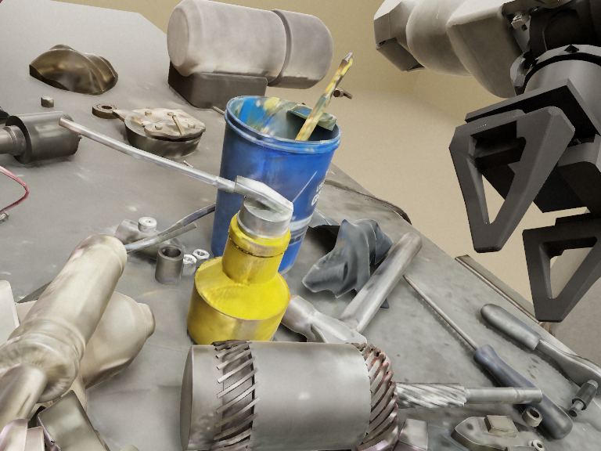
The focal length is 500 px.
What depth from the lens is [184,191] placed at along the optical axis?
0.618 meters

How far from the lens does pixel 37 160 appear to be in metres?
0.573

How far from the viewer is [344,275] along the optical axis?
493 mm

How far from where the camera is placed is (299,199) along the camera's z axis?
0.461 metres

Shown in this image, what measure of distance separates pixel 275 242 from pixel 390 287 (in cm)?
19.0

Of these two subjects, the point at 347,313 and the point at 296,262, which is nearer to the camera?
the point at 347,313

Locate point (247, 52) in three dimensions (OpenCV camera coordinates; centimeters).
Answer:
(-9.2, -30.2, 86.9)

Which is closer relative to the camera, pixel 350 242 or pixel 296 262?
pixel 350 242

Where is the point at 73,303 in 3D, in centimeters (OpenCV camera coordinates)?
(-11.3, 3.9, 24.8)

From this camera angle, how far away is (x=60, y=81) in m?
0.797

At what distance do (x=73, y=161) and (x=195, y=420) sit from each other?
1.431 ft

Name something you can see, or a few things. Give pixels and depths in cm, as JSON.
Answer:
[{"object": "steel hammer", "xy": [381, 284], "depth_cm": 50.0}, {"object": "yellow oil can", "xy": [223, 287], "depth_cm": 38.1}, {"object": "large gray armature", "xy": [320, 409], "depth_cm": 31.0}, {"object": "steel ratchet", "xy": [587, 380], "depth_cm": 47.3}]

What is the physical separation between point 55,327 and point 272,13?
819 mm

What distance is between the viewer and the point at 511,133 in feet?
0.915

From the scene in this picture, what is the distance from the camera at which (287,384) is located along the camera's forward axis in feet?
1.008

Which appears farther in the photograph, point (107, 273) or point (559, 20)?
point (559, 20)

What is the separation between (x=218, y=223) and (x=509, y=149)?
0.975 feet

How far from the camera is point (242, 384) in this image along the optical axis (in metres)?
0.304
